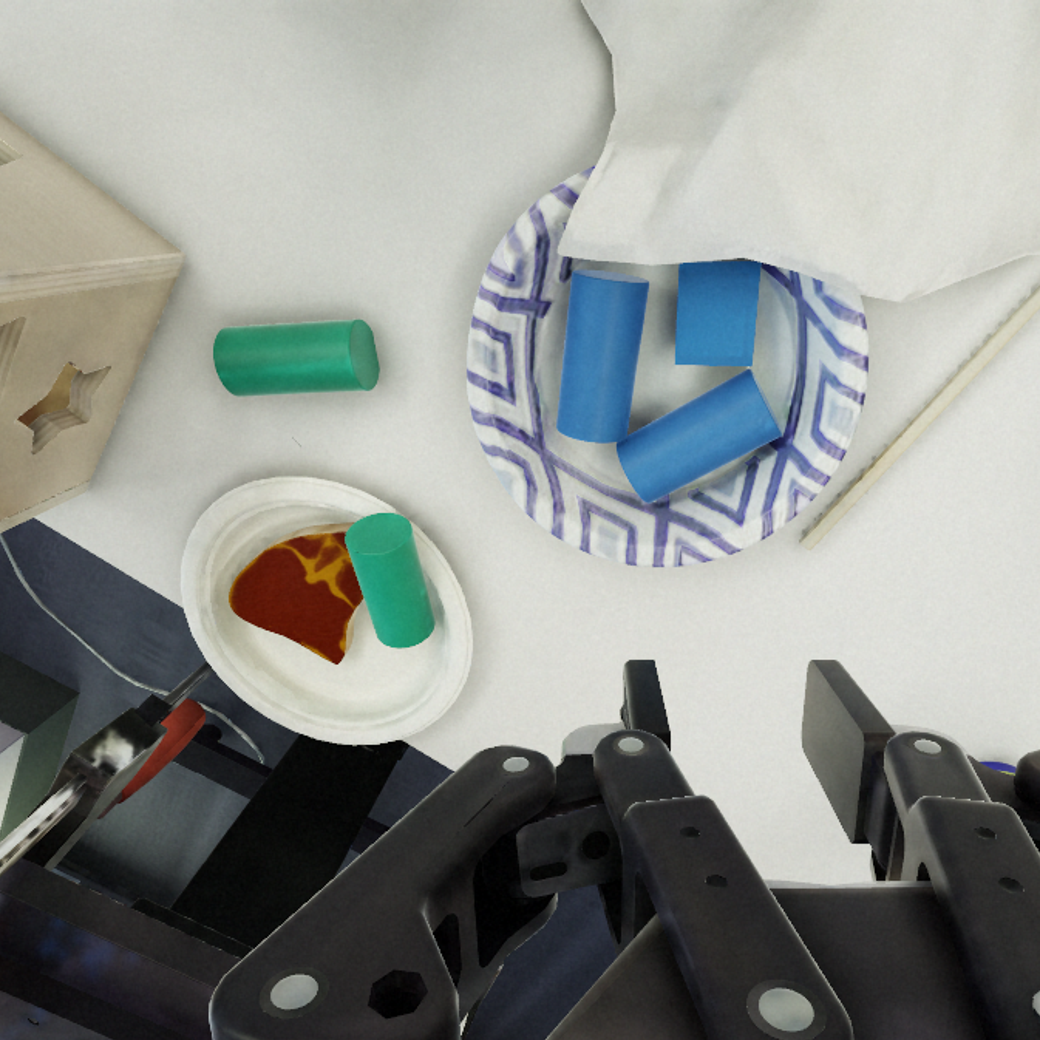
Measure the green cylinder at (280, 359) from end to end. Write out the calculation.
True size ≈ 6.5 cm
Edge pixels: (214, 363), (376, 354)
Size in pixels = sqrt((376 - 214)^2 + (363 - 354)^2) = 162 px
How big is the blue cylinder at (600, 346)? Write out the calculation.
True size ≈ 6.3 cm
Edge pixels: (587, 441), (611, 272)
Size in pixels = sqrt((611 - 587)^2 + (441 - 272)^2) = 171 px
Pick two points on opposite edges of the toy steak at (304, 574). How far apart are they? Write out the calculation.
True size ≈ 5.3 cm
Edge pixels: (259, 553), (361, 601)
Size in pixels = sqrt((361 - 259)^2 + (601 - 553)^2) = 113 px
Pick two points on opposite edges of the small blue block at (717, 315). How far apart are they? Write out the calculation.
True size ≈ 3.7 cm
Edge pixels: (715, 365), (720, 261)
Size in pixels = sqrt((720 - 715)^2 + (365 - 261)^2) = 104 px
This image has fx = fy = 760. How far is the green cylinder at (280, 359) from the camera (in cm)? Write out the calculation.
Depth = focal length * true size / size in pixels = 760 * 6.5 / 162 = 30.5 cm
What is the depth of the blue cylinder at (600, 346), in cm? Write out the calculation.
Depth = focal length * true size / size in pixels = 760 * 6.3 / 171 = 28.0 cm
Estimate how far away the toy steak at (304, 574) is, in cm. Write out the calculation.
Depth = focal length * true size / size in pixels = 760 * 5.3 / 113 = 35.6 cm
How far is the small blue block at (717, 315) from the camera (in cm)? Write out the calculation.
Depth = focal length * true size / size in pixels = 760 * 3.7 / 104 = 27.0 cm
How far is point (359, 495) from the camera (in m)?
0.345
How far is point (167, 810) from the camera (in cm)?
161.0
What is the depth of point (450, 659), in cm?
37.6
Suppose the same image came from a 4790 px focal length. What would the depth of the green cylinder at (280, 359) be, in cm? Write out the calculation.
Depth = focal length * true size / size in pixels = 4790 * 6.5 / 162 = 192.2 cm
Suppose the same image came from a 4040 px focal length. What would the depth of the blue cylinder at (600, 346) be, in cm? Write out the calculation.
Depth = focal length * true size / size in pixels = 4040 * 6.3 / 171 = 148.8 cm
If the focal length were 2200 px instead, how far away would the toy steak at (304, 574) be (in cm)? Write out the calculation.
Depth = focal length * true size / size in pixels = 2200 * 5.3 / 113 = 103.2 cm
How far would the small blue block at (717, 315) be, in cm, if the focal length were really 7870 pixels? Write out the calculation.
Depth = focal length * true size / size in pixels = 7870 * 3.7 / 104 = 280.0 cm
